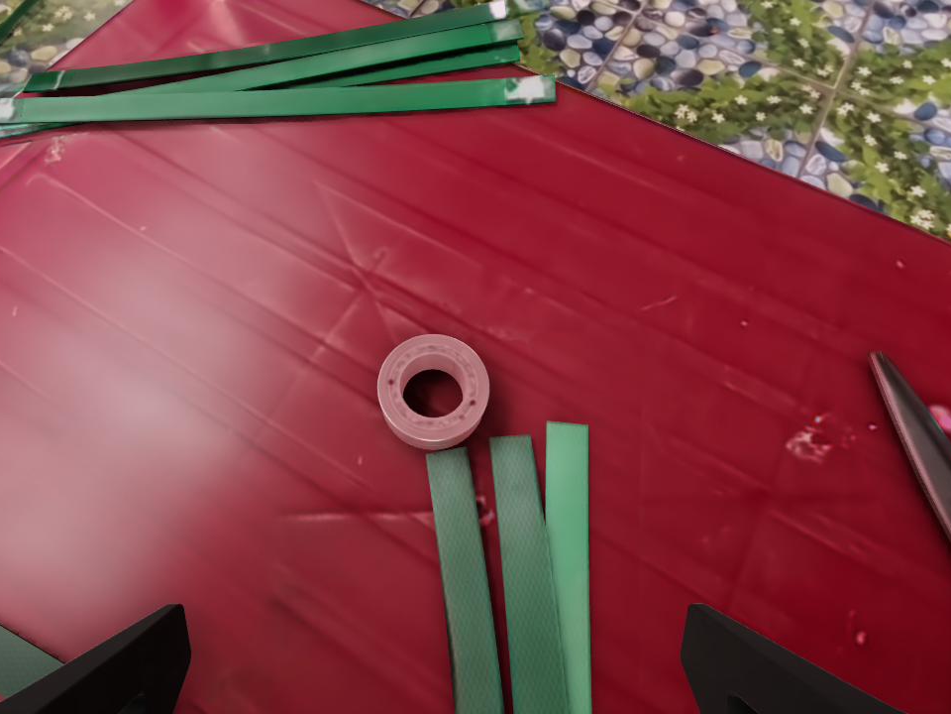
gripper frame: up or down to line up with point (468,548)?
down
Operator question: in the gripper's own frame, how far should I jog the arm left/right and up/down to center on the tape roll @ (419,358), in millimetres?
left: 4; up: 28
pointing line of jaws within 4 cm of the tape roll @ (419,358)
Yep
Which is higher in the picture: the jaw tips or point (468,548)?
Point (468,548)
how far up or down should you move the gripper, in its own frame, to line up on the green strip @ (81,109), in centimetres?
up: 13.2
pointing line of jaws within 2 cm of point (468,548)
Nope
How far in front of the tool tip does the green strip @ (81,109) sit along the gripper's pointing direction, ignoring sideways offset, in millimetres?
189
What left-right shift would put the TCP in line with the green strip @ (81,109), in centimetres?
left: 17.4
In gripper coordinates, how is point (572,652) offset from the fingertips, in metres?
right: 0.047; down: 0.059; forward: 0.050
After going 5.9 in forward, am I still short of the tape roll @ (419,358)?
Nope
